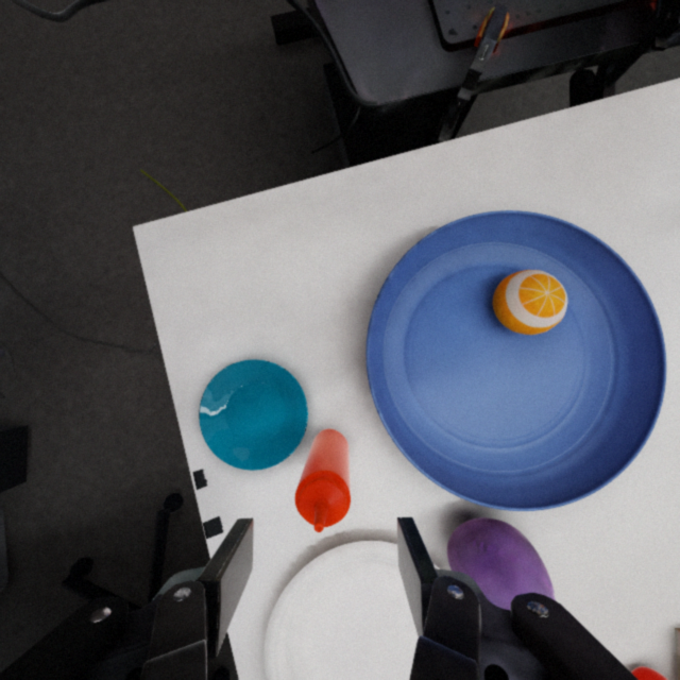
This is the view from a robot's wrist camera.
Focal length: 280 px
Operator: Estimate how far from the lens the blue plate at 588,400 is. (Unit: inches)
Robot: Close to 10 inches.
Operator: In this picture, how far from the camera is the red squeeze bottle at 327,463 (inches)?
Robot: About 7 inches.
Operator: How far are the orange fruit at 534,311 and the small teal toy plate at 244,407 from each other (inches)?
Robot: Somewhere around 10 inches.
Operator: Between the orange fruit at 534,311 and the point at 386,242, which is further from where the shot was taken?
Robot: That's the point at 386,242.
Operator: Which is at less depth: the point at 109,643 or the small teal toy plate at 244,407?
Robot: Should be the point at 109,643.
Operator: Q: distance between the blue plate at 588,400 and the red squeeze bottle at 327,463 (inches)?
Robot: ~10 inches
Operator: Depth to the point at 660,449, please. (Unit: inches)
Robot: Approximately 11 inches.
